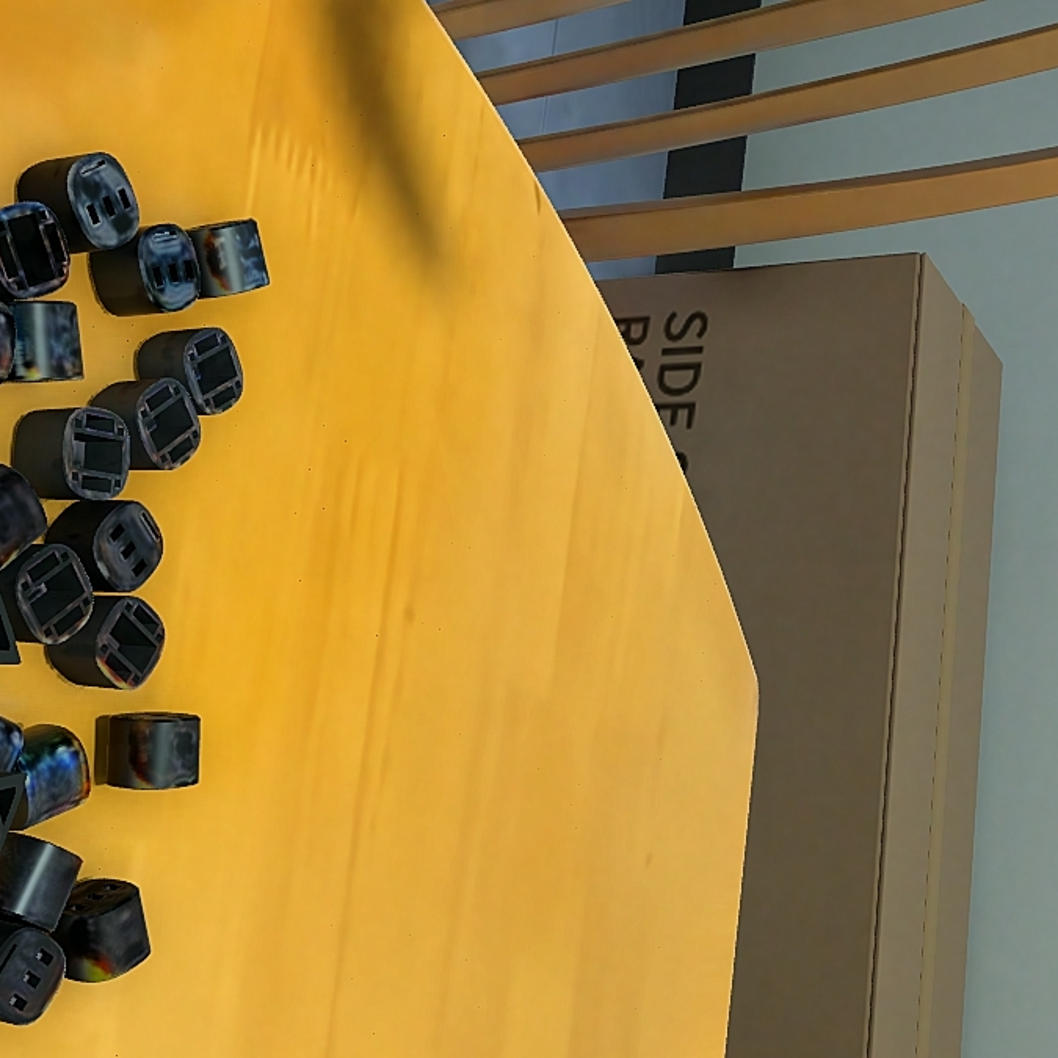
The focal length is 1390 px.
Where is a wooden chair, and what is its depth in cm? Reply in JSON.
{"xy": [712, 228], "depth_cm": 93.7}
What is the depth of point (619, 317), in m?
1.630
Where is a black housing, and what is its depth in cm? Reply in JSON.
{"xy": [141, 743], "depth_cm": 25.2}
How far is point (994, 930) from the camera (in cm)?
178.6
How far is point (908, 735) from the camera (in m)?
1.465
